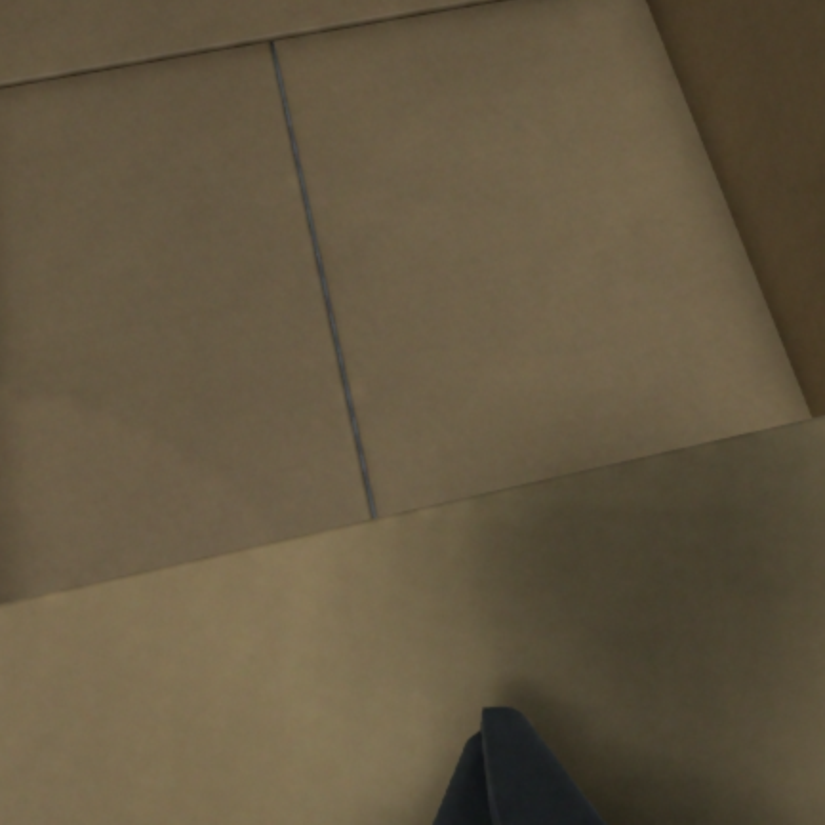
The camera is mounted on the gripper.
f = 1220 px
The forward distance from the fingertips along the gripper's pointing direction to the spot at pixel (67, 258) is 24 centimetres.
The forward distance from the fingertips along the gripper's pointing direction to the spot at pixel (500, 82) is 28 centimetres.
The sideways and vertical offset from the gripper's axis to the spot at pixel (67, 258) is 10 centimetres left and 3 centimetres down.
